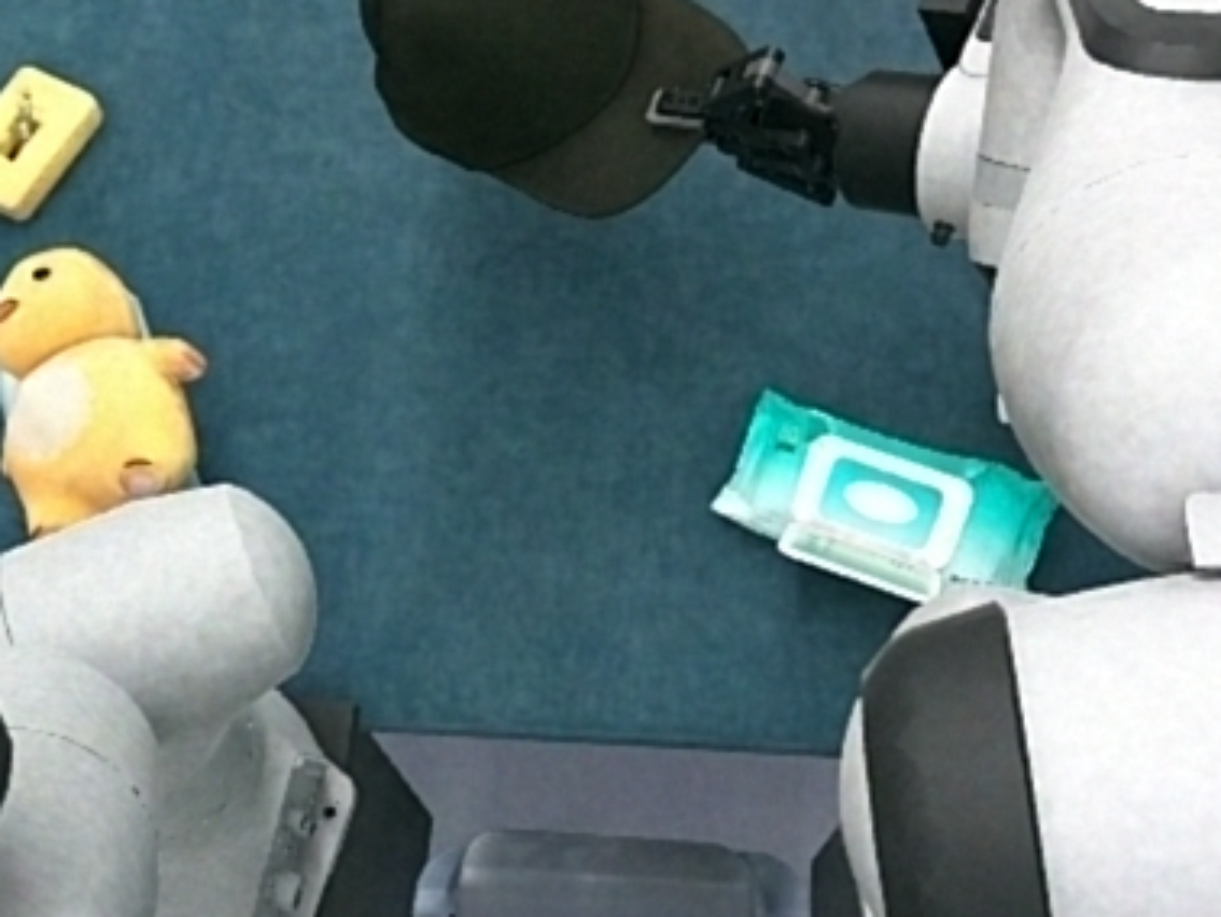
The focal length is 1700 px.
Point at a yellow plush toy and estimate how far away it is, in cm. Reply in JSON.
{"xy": [75, 356], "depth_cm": 109.2}
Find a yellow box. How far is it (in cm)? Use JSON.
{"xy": [20, 175], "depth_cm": 127.7}
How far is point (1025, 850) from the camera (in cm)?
38.3
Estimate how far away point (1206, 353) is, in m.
0.41
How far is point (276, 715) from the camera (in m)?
1.04
